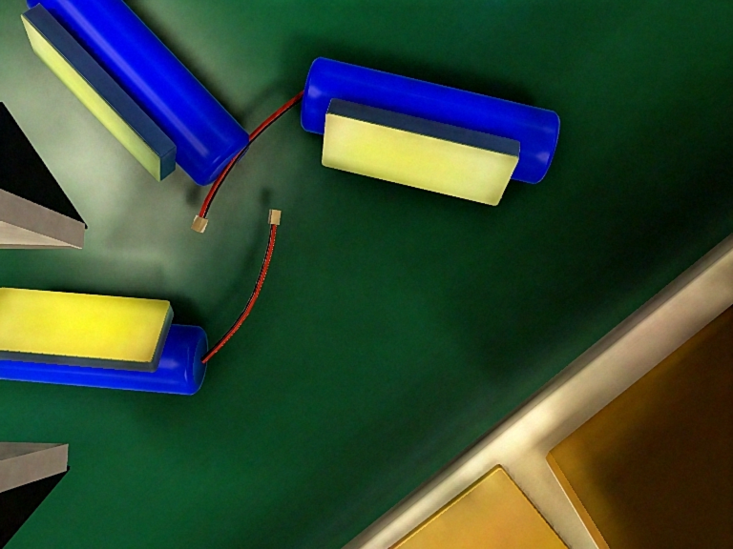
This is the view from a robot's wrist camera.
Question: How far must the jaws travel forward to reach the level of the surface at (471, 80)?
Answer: 2.6 cm

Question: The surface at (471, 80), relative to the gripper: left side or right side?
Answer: Right

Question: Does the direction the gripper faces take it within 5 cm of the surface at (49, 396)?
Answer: Yes

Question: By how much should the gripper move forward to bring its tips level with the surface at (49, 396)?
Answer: 4.7 cm

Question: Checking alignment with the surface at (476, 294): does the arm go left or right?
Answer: Right

